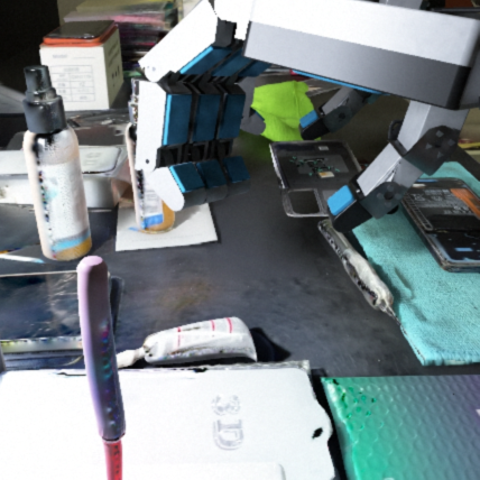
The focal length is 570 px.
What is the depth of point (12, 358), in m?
0.35
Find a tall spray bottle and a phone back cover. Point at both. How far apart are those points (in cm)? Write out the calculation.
Tall spray bottle: pixel (72, 225), depth ≈ 43.9 cm
Phone back cover: pixel (344, 156), depth ≈ 51.4 cm
Difference in the image plane ≈ 23.6 cm
Depth difference = 51.4 − 43.9 = 7.5 cm
Distance = √(difference in the image plane² + depth difference²) = √(23.6² + 7.5²) = 24.8 cm
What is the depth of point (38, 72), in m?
0.40
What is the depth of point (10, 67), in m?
1.14
